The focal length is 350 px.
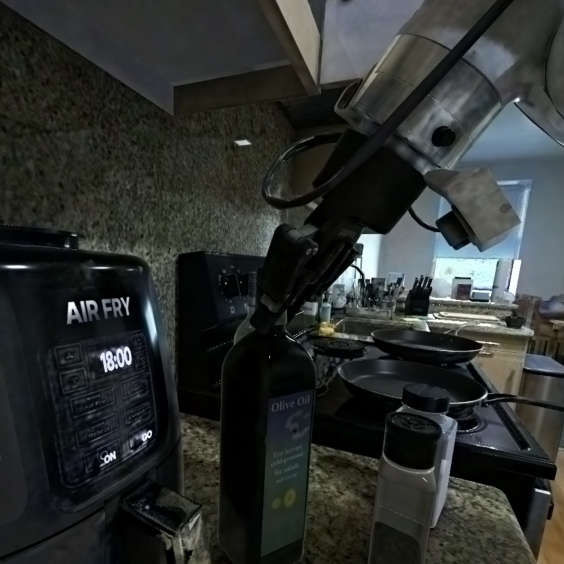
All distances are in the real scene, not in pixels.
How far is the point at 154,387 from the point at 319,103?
122.3 centimetres

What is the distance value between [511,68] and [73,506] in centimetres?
35.7

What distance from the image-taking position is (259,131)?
1.096 metres

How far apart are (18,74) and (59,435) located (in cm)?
43.9

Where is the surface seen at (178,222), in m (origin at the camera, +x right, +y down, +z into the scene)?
(-0.213, -0.114, 0.720)

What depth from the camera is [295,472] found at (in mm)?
324

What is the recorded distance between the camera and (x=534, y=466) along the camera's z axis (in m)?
0.522

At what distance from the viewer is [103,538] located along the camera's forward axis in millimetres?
183

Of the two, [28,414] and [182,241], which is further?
[182,241]

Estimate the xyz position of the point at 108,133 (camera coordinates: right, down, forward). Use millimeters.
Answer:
(-264, -219, 541)

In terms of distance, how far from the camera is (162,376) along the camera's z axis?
25.5cm

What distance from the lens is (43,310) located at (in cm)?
17.5

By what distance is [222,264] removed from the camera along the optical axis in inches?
29.55

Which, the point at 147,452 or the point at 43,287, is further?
the point at 147,452

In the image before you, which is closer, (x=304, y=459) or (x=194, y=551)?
(x=194, y=551)

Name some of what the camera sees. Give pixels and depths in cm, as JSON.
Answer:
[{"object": "dark green bottle", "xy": [256, 547], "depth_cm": 30.1}, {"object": "small spice jar", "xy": [404, 467], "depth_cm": 33.1}, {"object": "black frying pan", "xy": [380, 373], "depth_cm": 84.3}]

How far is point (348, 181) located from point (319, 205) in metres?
0.025

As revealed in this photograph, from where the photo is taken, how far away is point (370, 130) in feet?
0.883
